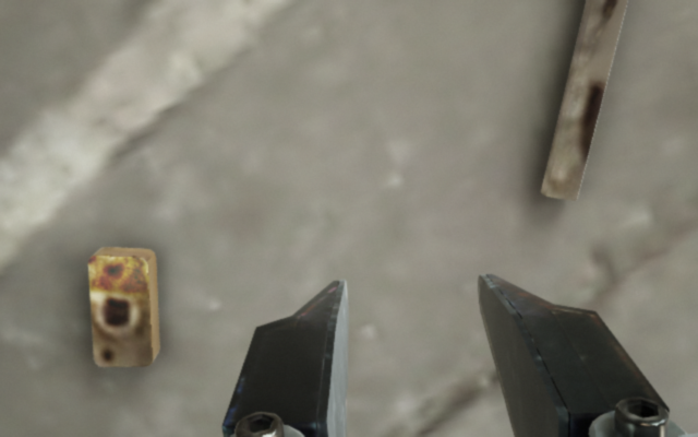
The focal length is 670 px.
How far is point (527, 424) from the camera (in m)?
0.10
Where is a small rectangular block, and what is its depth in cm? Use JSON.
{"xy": [135, 316], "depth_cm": 21.8}
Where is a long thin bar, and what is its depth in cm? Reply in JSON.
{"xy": [586, 63], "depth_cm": 19.2}
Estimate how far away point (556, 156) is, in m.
0.20
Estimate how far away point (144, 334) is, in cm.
22.0
